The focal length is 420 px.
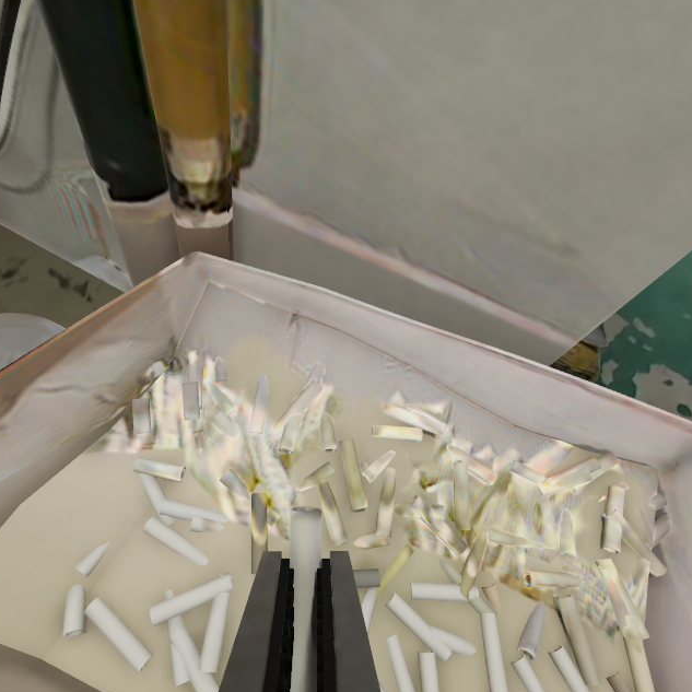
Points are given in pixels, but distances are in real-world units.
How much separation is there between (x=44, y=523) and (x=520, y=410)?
9.00 inches

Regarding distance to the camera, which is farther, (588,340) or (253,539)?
(588,340)

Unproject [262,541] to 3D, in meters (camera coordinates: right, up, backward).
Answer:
(-0.036, -0.084, -0.179)

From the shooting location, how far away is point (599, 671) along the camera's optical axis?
0.188 meters

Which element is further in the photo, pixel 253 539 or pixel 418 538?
pixel 418 538

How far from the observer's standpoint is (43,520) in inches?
6.36

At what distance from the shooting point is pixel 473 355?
21.0 centimetres

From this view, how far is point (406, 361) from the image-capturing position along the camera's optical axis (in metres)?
0.228

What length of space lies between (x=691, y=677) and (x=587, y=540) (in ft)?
0.185

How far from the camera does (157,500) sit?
184mm

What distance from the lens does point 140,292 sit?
7.19 inches

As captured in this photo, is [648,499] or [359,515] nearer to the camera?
[359,515]

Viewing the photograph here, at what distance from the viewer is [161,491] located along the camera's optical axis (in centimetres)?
18.7

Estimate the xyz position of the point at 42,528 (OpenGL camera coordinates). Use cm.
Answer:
(-12.2, -7.3, -16.1)

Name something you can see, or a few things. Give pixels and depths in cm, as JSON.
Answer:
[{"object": "sleeve", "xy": [356, 496], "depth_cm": 19.5}, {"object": "black cord", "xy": [3, 37], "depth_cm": 20.6}]

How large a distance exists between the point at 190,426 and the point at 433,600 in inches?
5.47

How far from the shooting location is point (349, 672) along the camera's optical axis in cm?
6.8

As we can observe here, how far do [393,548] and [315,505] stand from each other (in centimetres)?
4.3
